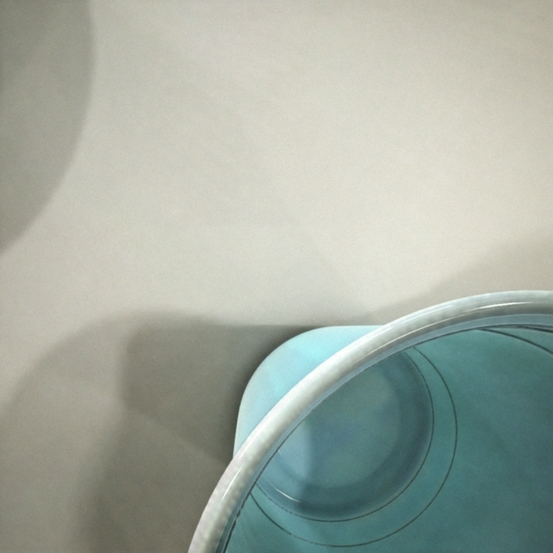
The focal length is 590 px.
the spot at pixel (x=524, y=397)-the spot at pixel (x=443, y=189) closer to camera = The spot at pixel (x=524, y=397).
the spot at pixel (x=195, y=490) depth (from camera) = 19 centimeters.
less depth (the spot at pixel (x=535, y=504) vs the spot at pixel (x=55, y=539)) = The spot at pixel (x=535, y=504).
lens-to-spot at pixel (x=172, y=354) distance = 19 centimeters.
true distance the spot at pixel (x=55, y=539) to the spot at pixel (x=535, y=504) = 14 centimeters.
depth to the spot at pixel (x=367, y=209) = 20 centimeters.
